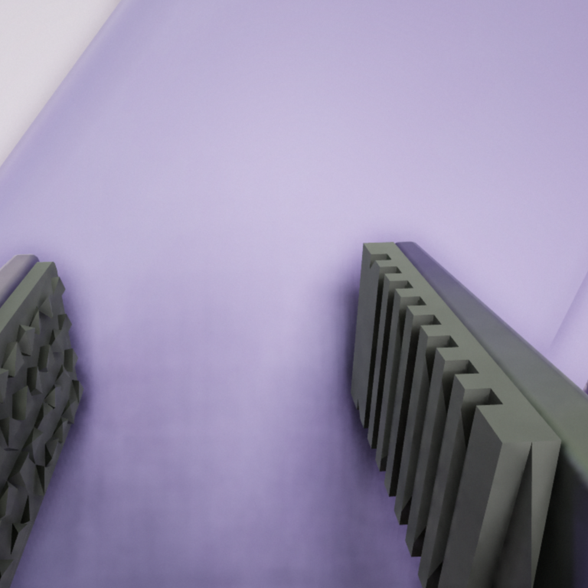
- the spot at pixel (541, 276) lateral displacement from the fingertips (mm; positive means left): -52
- lateral correction for the spot at pixel (27, 134): left
- the spot at pixel (541, 276) ahead of fingertips along the tool axis (mm): 11
